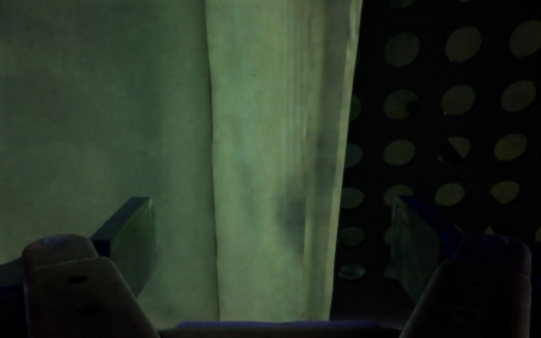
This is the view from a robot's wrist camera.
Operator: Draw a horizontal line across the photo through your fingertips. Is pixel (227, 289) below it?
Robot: Yes.
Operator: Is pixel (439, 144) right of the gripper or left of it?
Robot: Compared with the jaws, pixel (439, 144) is off to the right.
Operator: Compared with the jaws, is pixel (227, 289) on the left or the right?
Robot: Relative to the end effector, pixel (227, 289) falls on the left.
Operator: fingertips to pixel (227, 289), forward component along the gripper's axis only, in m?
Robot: For the fingertips to be even with pixel (227, 289), the arm must advance 0.051 metres.
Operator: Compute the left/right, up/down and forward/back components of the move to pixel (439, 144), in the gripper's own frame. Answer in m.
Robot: Using the gripper's own axes, the move from the fingertips to pixel (439, 144) is 0.069 metres right, 0.019 metres up and 0.049 metres forward.
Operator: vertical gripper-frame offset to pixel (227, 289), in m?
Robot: The TCP, moving up or down in the tool frame to center on pixel (227, 289), needs to go 0.047 metres down.
